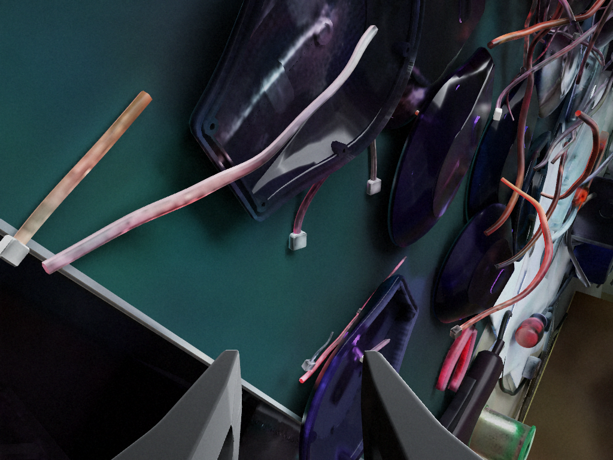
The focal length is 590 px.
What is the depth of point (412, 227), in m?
0.312
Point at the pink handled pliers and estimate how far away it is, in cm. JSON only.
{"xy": [469, 336], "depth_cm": 49.1}
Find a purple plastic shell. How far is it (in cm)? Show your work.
Position in the image: (459, 120)
Edge pixels: (400, 246), (480, 46)
Size in pixels = √((480 - 400)² + (246 - 46)²) = 215 px
Real size ≈ 11.9 cm
Distance from the camera = focal length · real size / size in pixels = 590 · 11.9 / 215 = 32.7 cm
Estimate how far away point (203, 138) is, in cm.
17.1
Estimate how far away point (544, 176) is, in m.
0.551
